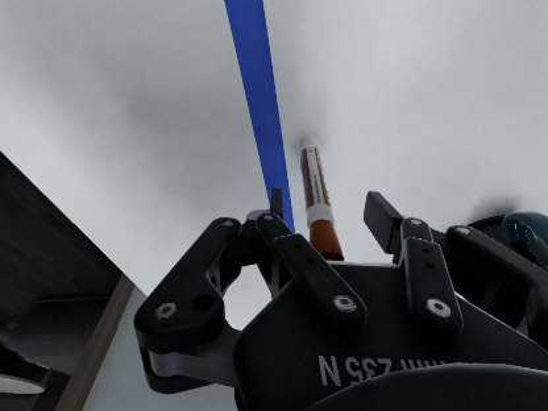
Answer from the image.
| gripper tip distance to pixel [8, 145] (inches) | 11 |
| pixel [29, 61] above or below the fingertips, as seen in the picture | above |
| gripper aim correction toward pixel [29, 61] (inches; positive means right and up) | -8, +4 |
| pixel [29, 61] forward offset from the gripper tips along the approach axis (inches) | 2 |
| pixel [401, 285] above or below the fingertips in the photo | below |
